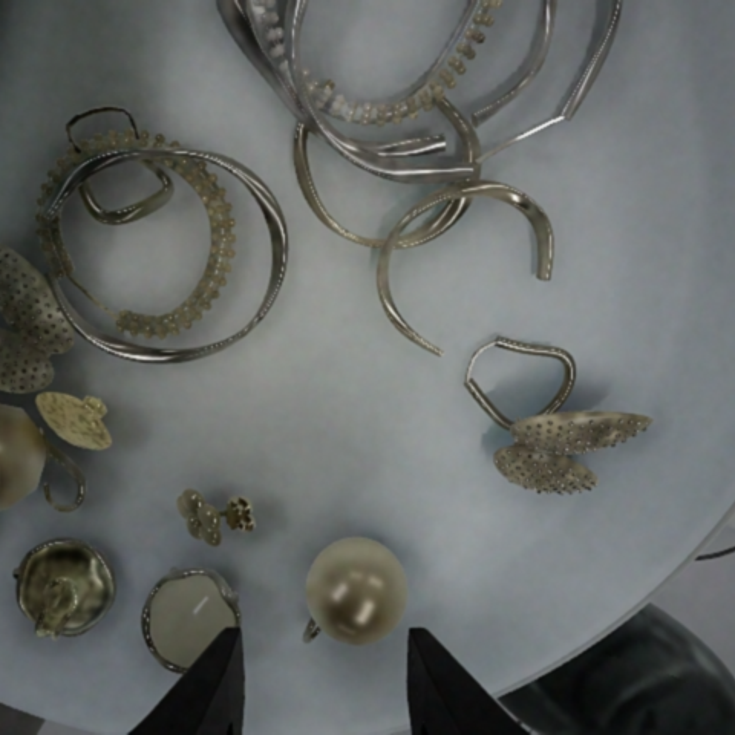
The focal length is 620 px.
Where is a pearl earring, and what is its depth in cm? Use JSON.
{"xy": [349, 590], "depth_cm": 11.3}
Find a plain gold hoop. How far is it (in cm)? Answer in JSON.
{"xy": [299, 135], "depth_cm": 10.1}
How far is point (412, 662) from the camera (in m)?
0.103
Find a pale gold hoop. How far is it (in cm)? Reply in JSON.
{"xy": [469, 189], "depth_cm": 10.1}
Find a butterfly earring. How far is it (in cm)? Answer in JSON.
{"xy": [48, 325], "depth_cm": 10.9}
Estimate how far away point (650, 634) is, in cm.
52.4
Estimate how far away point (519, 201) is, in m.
0.103
